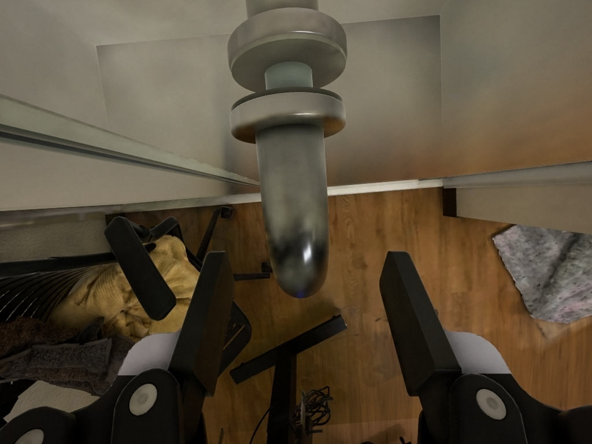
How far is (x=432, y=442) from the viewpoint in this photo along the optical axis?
63 mm

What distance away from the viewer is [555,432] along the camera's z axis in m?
0.05

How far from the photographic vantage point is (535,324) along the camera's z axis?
4.193ft

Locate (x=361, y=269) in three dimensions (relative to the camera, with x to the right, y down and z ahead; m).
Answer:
(0.323, 0.232, 1.246)

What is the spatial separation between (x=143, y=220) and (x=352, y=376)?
1.31 meters

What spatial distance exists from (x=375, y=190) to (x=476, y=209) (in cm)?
40.2

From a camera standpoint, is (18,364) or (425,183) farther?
(425,183)

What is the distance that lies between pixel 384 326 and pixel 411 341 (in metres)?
1.37

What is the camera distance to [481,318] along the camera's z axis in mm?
1274

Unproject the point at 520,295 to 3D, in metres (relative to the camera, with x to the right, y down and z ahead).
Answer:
(1.117, 0.365, 1.261)

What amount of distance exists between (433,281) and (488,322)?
1.176 ft

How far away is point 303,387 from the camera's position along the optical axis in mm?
1314

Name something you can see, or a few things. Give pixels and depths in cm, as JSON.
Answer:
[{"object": "black chair", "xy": [134, 262], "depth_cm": 46.3}]

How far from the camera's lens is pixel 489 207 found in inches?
36.46

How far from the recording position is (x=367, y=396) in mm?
1320

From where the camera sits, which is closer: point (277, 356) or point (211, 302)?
point (211, 302)

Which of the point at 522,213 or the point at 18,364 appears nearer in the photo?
the point at 18,364

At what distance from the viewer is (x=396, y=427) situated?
1.34 m
